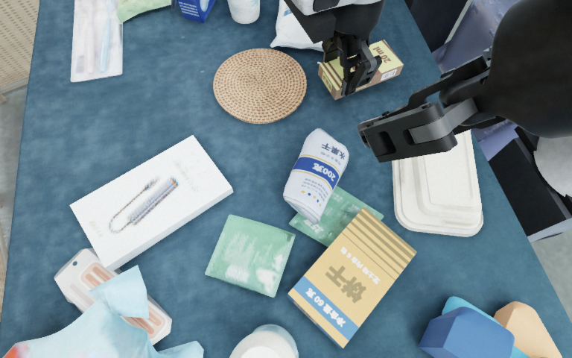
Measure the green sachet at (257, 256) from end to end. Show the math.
Physical span ≈ 9.7 cm
Opposite edges: (217, 243), (285, 266)
Apparent span = √((285 - 217)² + (266 - 243)²) = 72 px
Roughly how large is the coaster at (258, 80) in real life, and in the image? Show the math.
Physical span ≈ 15.7 cm
Opposite edges: (213, 86), (306, 86)
Apparent span = 306 - 213 = 93 px
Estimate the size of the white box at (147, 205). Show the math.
Physical span ≈ 19.2 cm
Opposite edges: (88, 239), (216, 166)
Apparent span = √((216 - 88)² + (239 - 166)²) = 147 px
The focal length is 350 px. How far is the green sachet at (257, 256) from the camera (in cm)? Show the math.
Depth = focal length · physical span / apparent span = 350 · 9.7 / 72 = 47.2 cm
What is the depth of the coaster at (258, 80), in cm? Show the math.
Depth = focal length · physical span / apparent span = 350 · 15.7 / 93 = 59.1 cm
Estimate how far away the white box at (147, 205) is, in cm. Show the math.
Depth = focal length · physical span / apparent span = 350 · 19.2 / 147 = 45.7 cm
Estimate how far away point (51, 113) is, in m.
0.565
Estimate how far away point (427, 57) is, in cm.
62.1
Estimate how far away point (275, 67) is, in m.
0.599
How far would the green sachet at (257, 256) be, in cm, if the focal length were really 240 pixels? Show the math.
Depth = focal length · physical span / apparent span = 240 · 9.7 / 72 = 32.3 cm
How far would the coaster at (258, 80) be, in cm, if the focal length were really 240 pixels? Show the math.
Depth = focal length · physical span / apparent span = 240 · 15.7 / 93 = 40.5 cm
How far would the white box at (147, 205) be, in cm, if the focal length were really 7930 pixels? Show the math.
Depth = focal length · physical span / apparent span = 7930 · 19.2 / 147 = 1035.8 cm
